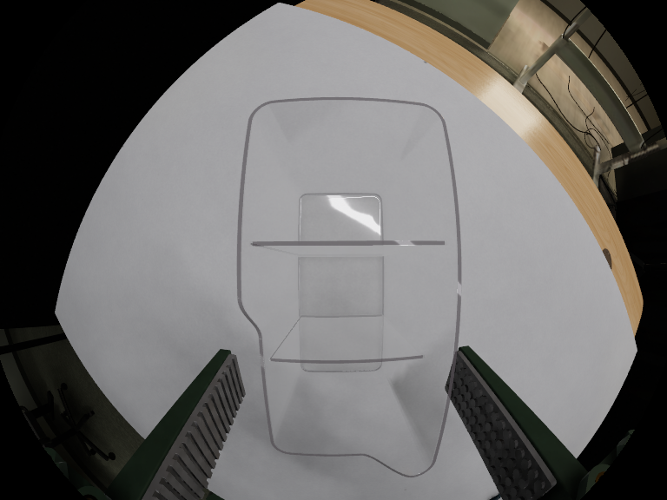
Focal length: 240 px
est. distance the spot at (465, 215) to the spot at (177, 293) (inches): 9.1
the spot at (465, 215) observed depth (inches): 6.4
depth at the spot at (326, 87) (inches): 6.7
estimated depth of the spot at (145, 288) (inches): 6.3
